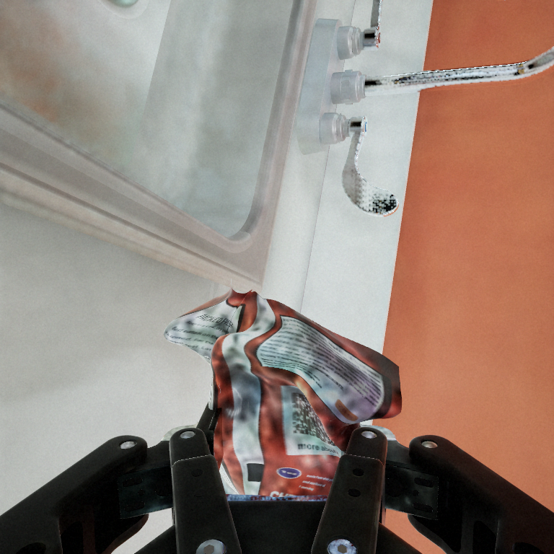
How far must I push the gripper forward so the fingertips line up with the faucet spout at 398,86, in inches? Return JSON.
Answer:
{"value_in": 9.0}
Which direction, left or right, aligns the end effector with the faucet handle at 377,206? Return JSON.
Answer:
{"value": "right"}
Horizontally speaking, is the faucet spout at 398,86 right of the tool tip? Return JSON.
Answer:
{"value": true}
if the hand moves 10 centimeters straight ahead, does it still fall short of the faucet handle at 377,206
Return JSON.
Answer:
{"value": true}
